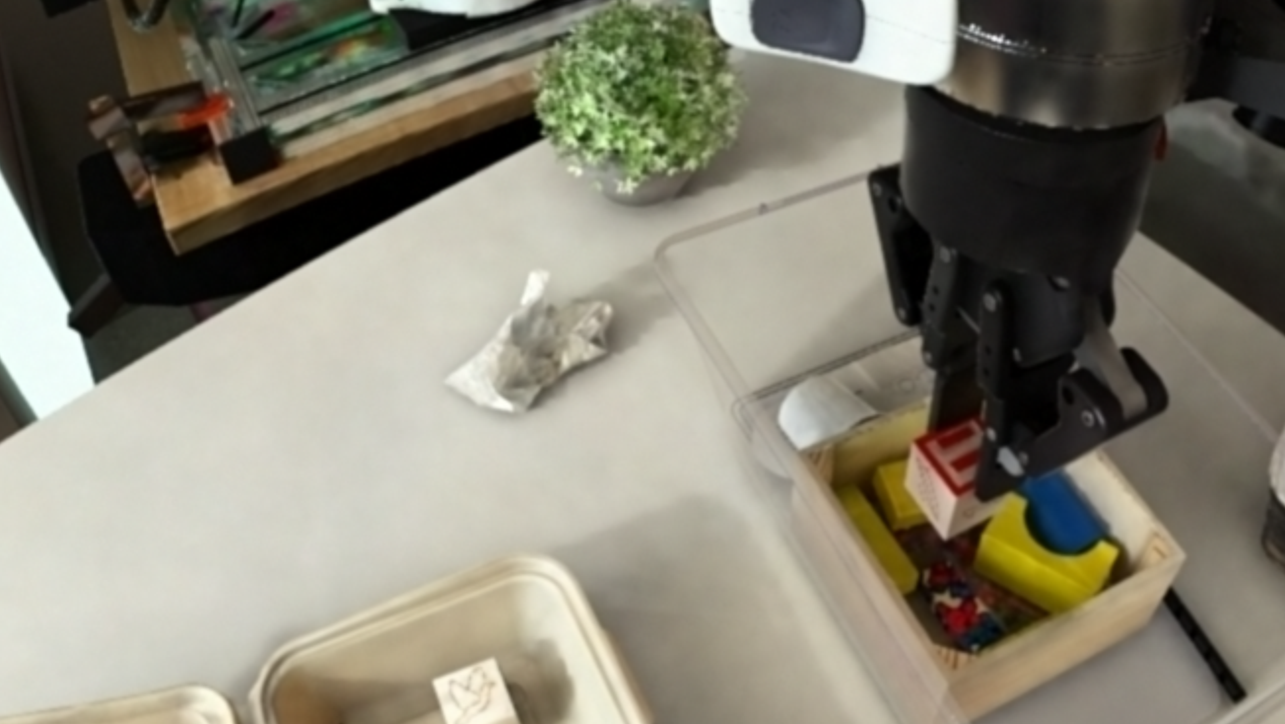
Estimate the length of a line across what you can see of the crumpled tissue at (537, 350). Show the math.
Actual span ≈ 7.7 cm
Edge pixels: (491, 408), (576, 304)
Apparent span = √((576 − 491)² + (408 − 304)²) = 134 px
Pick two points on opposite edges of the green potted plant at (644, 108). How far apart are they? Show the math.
Actual span ≈ 11.8 cm
Edge pixels: (578, 22), (692, 171)
Apparent span = √((692 − 578)² + (171 − 22)²) = 188 px
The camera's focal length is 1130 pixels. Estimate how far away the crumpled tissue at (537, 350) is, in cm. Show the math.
Depth = focal length × actual span ÷ apparent span = 1130 × 7.7 ÷ 134 = 64.9 cm
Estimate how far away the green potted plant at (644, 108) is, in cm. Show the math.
Depth = focal length × actual span ÷ apparent span = 1130 × 11.8 ÷ 188 = 70.9 cm
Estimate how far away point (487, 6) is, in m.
0.821
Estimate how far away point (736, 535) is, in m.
0.561
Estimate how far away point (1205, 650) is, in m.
0.479
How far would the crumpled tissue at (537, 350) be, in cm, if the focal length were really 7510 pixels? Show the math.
Depth = focal length × actual span ÷ apparent span = 7510 × 7.7 ÷ 134 = 431.5 cm
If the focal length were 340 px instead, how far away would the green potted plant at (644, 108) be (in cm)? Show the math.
Depth = focal length × actual span ÷ apparent span = 340 × 11.8 ÷ 188 = 21.3 cm
